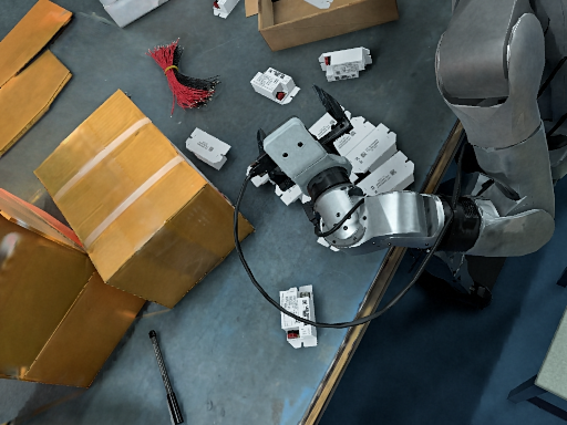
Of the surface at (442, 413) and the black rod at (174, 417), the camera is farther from the surface at (442, 413).
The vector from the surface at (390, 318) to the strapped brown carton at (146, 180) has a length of 3.1 feet.
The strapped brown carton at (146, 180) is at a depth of 2.1 feet.
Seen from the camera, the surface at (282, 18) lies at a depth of 2.9 feet.
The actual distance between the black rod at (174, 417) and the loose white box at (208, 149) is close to 1.3 feet.
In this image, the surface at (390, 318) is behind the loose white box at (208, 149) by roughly 1.9 feet.
